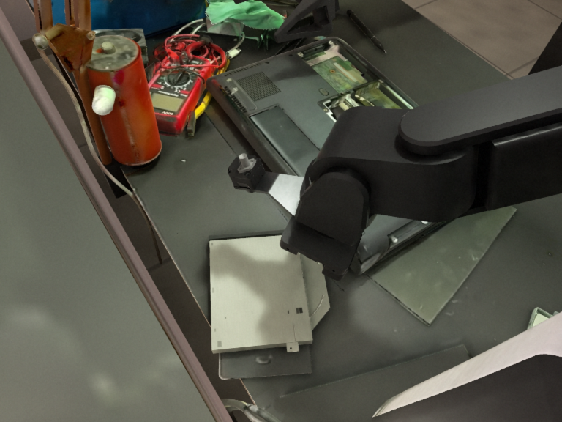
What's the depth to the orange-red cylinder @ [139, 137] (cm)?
51.4cm
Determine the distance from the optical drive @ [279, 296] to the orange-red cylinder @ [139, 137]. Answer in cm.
25.5cm
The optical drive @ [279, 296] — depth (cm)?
45.6cm
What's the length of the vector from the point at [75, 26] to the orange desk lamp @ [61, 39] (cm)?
1.9cm
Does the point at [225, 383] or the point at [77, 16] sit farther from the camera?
The point at [225, 383]
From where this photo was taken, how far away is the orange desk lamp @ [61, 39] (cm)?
39.7cm
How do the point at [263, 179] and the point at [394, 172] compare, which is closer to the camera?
The point at [394, 172]
